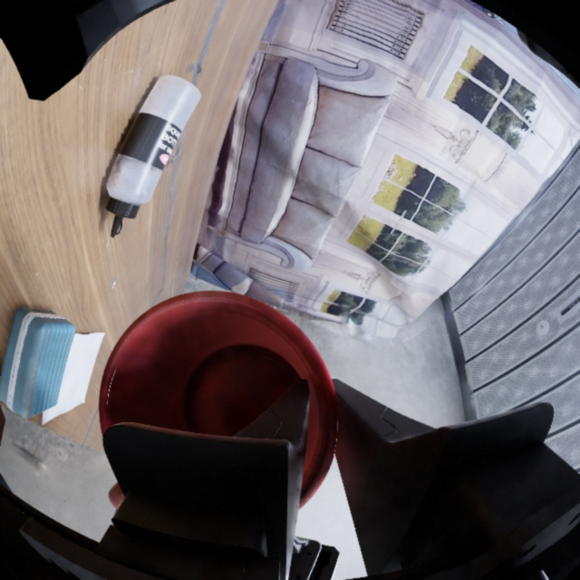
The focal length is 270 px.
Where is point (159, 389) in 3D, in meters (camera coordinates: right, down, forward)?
(-0.066, 0.050, 0.123)

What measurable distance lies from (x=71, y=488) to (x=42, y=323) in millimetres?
708

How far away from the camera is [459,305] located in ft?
5.228

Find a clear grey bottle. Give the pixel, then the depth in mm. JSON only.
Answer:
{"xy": [153, 130], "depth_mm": 244}

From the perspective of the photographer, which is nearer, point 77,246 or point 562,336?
point 77,246

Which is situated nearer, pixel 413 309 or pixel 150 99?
pixel 150 99

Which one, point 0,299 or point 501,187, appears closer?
point 0,299

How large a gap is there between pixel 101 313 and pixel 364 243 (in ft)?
2.364

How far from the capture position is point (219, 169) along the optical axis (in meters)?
0.747

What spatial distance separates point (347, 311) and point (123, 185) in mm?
935

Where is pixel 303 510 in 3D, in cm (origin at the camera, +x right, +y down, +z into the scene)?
(4.2, 71.0, 68.4)

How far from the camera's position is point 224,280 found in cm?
101.3

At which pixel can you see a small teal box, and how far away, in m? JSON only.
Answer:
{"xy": [44, 360], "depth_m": 0.188}

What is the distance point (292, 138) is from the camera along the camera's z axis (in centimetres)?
61.2

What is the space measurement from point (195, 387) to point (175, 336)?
5.7 cm

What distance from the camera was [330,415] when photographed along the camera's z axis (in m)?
0.080

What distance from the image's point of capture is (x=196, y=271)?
1.030 m

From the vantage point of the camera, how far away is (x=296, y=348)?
9.2 cm

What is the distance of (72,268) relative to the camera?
0.264 meters
